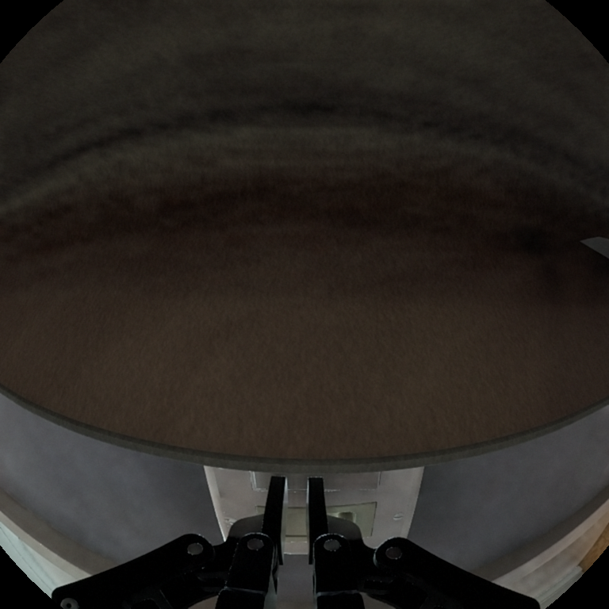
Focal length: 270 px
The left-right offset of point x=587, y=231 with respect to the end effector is 21.9 centimetres to the right.
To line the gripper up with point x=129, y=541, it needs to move 14.4 centimetres to the left.
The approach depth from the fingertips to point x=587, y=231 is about 1.7 centimetres.
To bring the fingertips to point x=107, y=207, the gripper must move 10.4 centimetres to the left, 14.0 centimetres up and 1.3 centimetres forward.
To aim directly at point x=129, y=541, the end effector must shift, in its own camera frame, down.
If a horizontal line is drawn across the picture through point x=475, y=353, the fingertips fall below it.
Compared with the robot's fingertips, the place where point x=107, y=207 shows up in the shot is higher.
